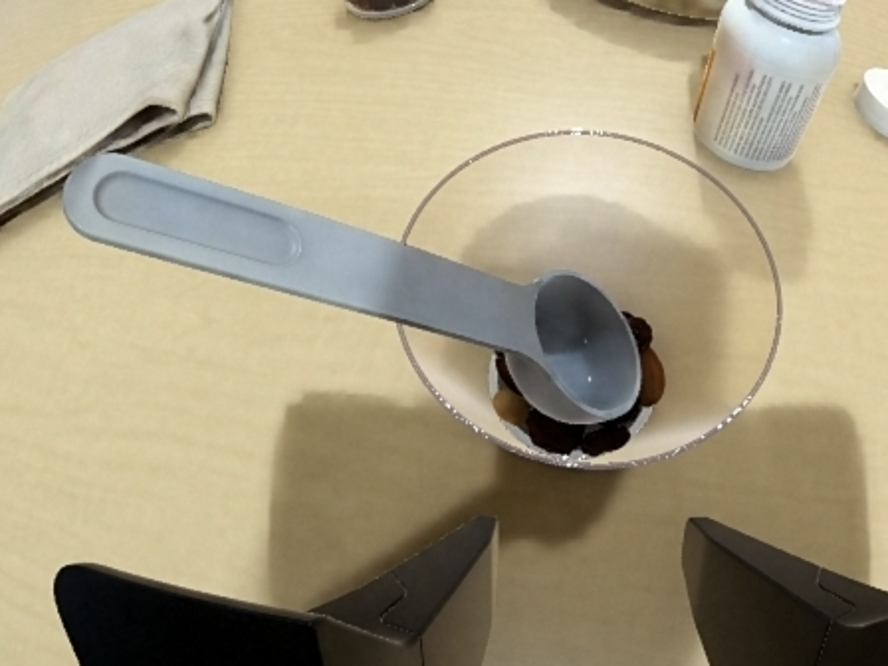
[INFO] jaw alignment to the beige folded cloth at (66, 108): 0.312m to the left, 0.169m up.
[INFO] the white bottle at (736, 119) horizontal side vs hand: Right.
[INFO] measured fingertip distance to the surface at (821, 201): 0.193m.
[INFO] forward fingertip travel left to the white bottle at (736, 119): 0.116m.
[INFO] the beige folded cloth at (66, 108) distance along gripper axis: 0.159m.
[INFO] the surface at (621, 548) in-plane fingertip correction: 0.015m to the right, 0.030m down.
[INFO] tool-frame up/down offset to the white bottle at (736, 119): 0.115m up.
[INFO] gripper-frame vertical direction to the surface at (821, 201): Up.
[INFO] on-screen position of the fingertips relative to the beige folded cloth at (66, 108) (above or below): Below.
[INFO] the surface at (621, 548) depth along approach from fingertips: 0.051m.
